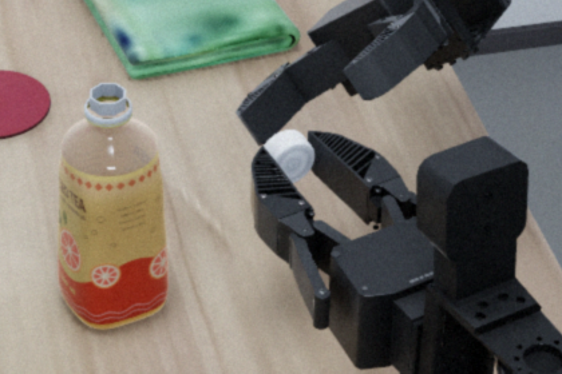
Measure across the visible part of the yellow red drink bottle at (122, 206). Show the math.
Physical size ~ 7.5 cm
Opposite edges: (58, 206), (164, 206)
Size in pixels = 164 - 58 = 106 px
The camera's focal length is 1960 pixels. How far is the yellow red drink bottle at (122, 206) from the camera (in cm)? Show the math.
Depth = focal length * physical size / size in pixels = 1960 * 7.5 / 106 = 138.7 cm
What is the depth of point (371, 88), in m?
1.22
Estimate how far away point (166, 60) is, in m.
1.64
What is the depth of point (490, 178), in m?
0.94
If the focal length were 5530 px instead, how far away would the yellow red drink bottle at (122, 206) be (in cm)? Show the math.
Depth = focal length * physical size / size in pixels = 5530 * 7.5 / 106 = 391.3 cm
